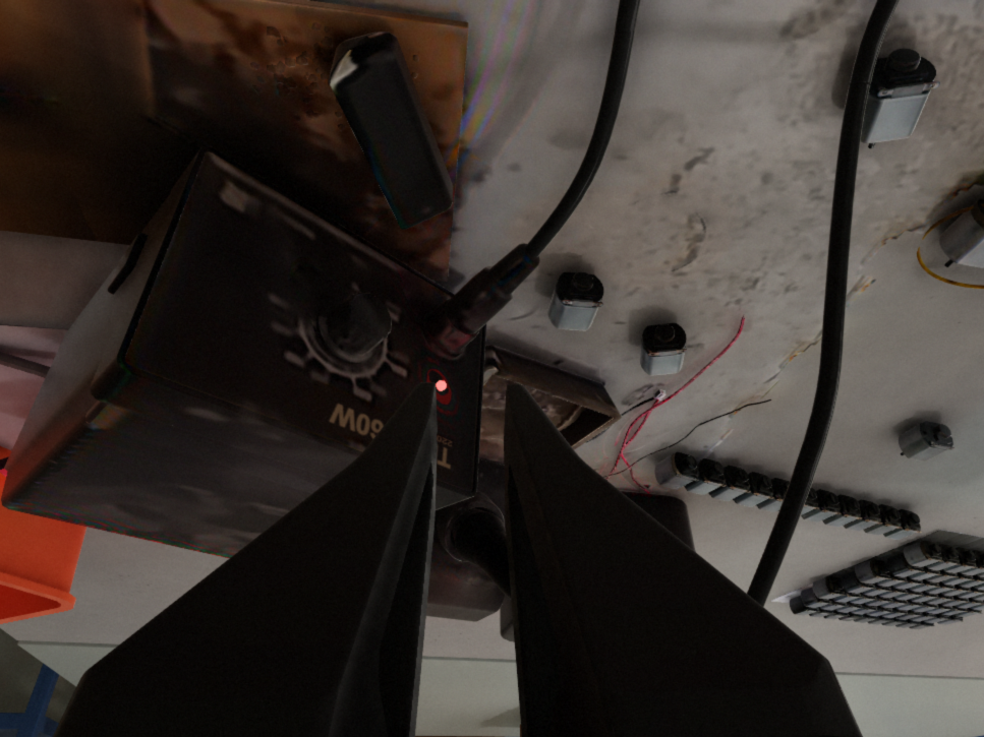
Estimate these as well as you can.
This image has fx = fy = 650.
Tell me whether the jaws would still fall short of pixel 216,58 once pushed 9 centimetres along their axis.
Yes.

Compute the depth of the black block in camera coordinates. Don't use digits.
Nineteen centimetres.

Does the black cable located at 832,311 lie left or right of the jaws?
Right.

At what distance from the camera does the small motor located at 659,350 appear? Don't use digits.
Twenty-eight centimetres.

